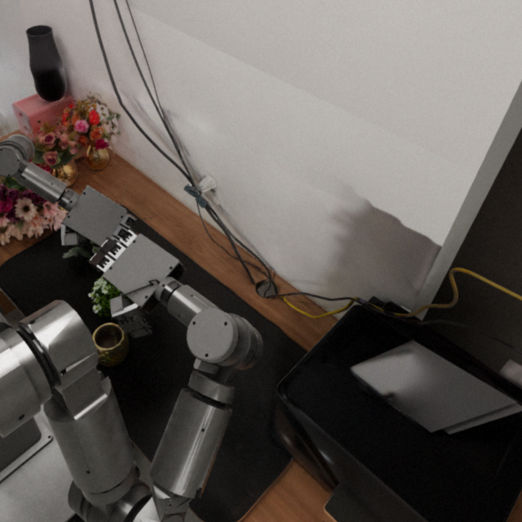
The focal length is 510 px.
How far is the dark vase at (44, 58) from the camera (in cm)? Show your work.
Real size ~ 22.6 cm
Edges: (36, 25), (55, 101)
Apparent size = sqrt((55 - 36)**2 + (101 - 25)**2) = 78 px
Distance = focal length * real size / apparent size = 510 * 22.6 / 78 = 147.8 cm
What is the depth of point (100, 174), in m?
1.51
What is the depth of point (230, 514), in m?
0.86
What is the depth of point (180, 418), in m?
0.64
